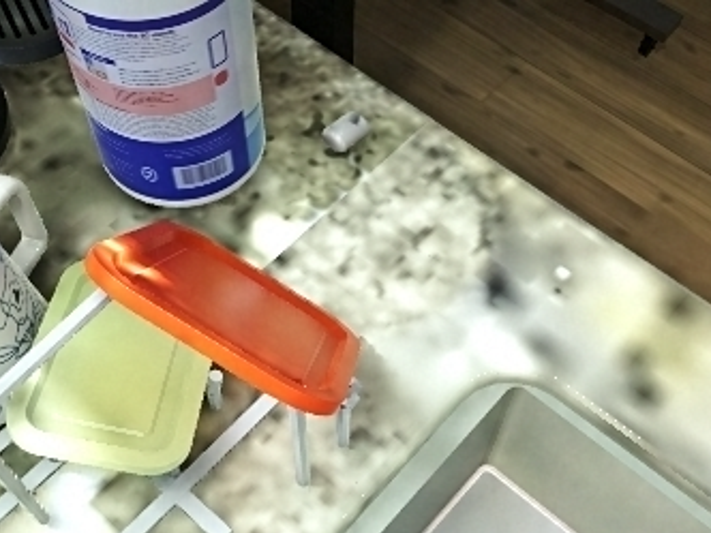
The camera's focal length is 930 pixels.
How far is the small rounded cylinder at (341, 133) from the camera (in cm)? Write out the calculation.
Physical size ~ 3.0 cm
Opposite edges: (327, 144), (363, 119)
Apparent size = sqrt((363 - 327)**2 + (144 - 119)**2) = 44 px
Depth = focal length * physical size / apparent size = 930 * 3.0 / 44 = 63.4 cm
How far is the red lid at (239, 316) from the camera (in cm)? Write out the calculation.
Physical size ~ 13.1 cm
Opposite edges: (111, 238), (350, 385)
Apparent size = sqrt((350 - 111)**2 + (385 - 238)**2) = 281 px
Depth = focal length * physical size / apparent size = 930 * 13.1 / 281 = 43.4 cm
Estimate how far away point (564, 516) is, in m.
0.649
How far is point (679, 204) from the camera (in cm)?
171.7
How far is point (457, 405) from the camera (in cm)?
54.9
